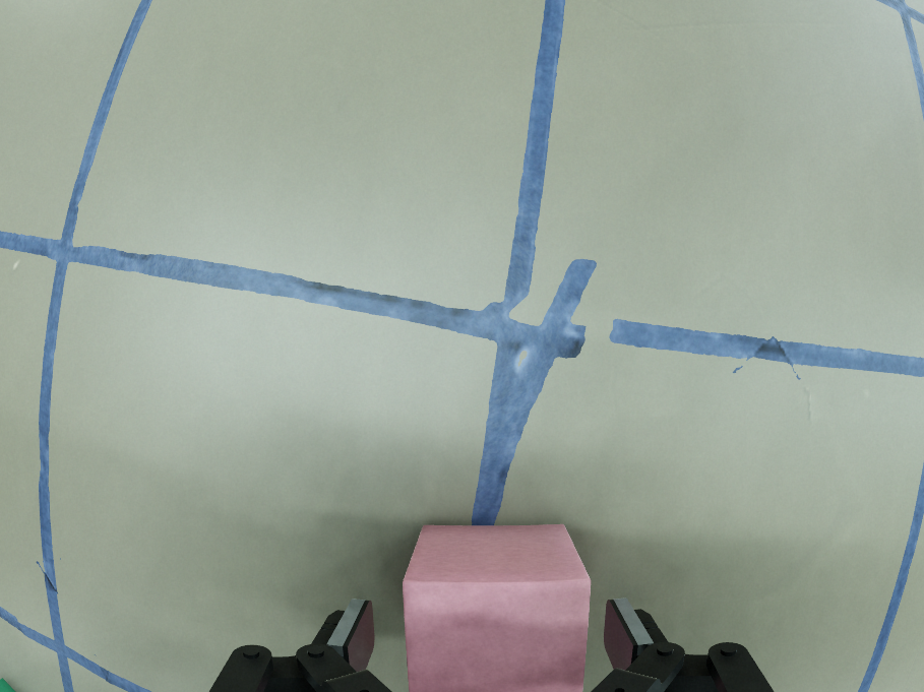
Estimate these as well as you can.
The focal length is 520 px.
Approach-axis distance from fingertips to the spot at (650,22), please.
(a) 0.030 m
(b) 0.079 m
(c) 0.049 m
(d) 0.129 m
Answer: (a)
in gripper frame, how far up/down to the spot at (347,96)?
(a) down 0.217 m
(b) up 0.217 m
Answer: (b)
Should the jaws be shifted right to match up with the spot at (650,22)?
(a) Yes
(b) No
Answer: (a)
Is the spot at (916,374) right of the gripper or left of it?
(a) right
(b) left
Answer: (a)
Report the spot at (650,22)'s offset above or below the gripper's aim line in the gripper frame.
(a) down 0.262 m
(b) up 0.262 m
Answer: (b)
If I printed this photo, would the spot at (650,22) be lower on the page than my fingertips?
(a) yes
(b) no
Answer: (b)
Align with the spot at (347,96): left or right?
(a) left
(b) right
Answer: (a)
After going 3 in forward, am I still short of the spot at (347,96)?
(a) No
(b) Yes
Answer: (a)
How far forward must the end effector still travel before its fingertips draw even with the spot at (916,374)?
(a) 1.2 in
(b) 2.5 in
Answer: (a)
